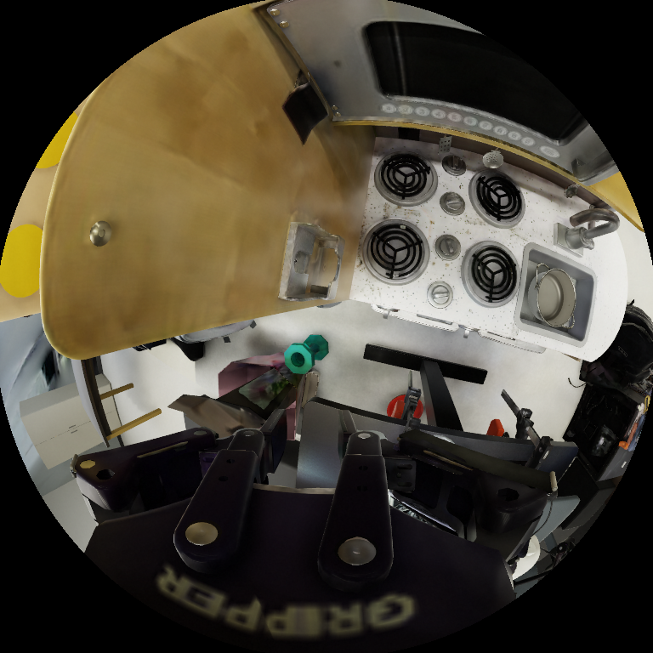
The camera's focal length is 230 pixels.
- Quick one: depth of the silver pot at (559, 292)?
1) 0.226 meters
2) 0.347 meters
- 2) 0.347 meters
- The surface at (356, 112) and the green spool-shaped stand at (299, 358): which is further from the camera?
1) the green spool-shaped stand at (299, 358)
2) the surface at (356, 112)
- 1) the green spool-shaped stand at (299, 358)
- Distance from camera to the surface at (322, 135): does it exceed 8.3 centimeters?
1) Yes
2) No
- 1) Yes
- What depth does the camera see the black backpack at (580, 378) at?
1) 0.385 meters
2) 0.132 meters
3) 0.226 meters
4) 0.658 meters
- 4) 0.658 meters
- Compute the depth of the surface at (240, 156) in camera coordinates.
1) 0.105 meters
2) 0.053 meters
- 1) 0.105 meters
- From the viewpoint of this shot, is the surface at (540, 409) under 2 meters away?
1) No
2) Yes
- 2) Yes
